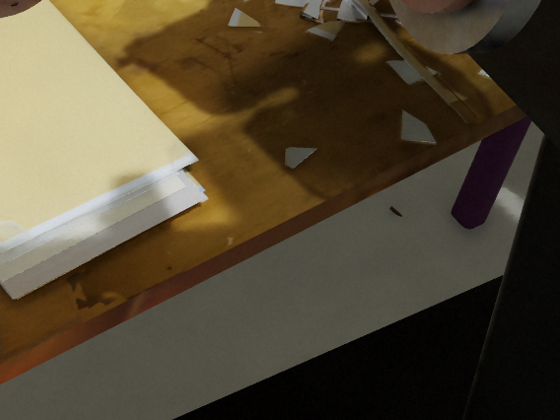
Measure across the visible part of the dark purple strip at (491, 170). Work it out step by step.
Actual size ≈ 4.7 cm
Edge pixels: (472, 161), (505, 176)
Apparent size = √((505 - 472)² + (176 - 161)²) = 36 px
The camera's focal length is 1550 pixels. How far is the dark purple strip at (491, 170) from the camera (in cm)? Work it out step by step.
Depth = focal length · actual size / apparent size = 1550 · 4.7 / 36 = 202.4 cm
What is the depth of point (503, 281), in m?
1.092
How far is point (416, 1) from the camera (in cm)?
70.7
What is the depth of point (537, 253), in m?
1.036
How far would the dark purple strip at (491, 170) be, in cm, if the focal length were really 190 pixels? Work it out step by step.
Depth = focal length · actual size / apparent size = 190 · 4.7 / 36 = 24.8 cm
